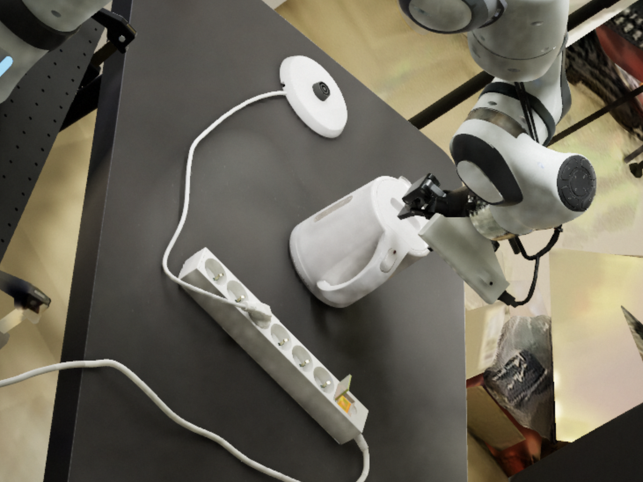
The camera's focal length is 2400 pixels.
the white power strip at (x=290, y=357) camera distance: 3.11 m
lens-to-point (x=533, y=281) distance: 3.07 m
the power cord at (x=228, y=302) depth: 3.03 m
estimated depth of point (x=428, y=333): 3.49 m
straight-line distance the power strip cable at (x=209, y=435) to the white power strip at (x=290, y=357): 0.21 m
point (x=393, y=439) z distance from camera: 3.28 m
